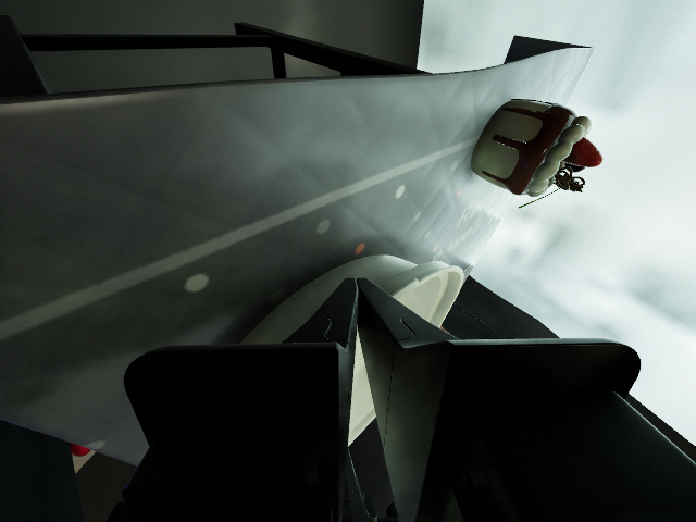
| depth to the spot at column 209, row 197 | 0.092 m |
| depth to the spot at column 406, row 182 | 0.173 m |
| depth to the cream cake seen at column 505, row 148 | 0.195 m |
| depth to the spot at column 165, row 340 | 0.113 m |
